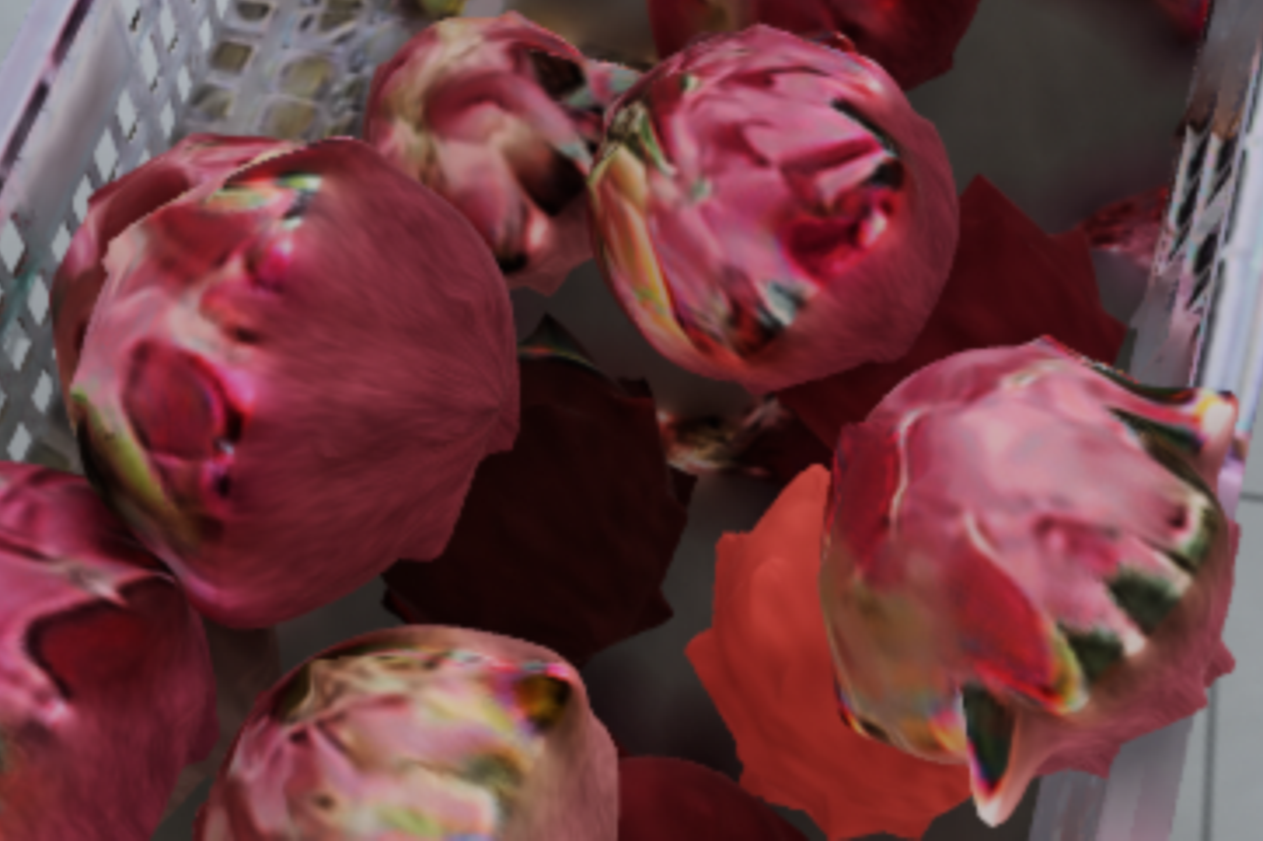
Query: How much jaw opening does the dragon fruit @ [971, 615] require? No need to be exact.
Result: about 9 cm
Query: how far away is the dragon fruit @ [971, 615] from the camera in this shot
No need to be exact.
Result: about 52 cm
